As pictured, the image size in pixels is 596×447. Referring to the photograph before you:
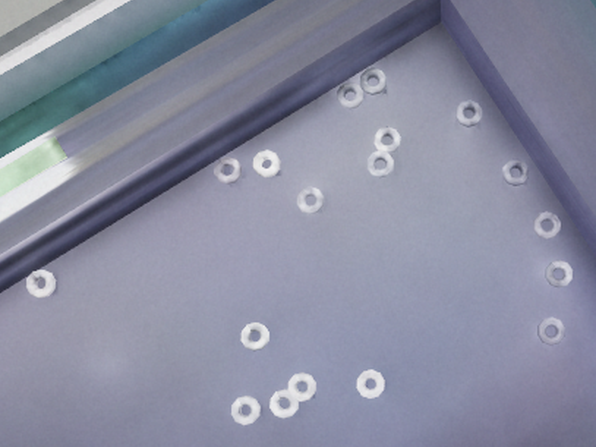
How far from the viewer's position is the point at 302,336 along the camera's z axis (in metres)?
0.17

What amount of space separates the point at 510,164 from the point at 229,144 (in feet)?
0.22

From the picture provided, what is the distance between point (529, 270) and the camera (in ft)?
0.56

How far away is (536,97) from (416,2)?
0.04m

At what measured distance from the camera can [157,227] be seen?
0.18 m

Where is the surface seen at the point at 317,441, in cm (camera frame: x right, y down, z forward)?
(0.5, 5.0, 17.1)

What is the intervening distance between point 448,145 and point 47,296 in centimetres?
10.0

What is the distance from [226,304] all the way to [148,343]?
0.065 ft

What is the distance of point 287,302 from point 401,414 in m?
0.04

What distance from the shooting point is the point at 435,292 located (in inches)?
6.78

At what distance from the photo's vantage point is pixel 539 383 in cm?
16.6

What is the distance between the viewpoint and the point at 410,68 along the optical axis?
18.1 centimetres

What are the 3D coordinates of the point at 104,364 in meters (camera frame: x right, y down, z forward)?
(-0.043, 0.032, 0.179)

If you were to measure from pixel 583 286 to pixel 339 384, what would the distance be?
0.202 ft

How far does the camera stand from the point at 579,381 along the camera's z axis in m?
0.17

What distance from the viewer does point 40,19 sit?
17.6cm

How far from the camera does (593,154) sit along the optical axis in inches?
6.45

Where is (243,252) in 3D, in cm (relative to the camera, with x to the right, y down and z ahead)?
(-1.2, 0.7, 17.9)
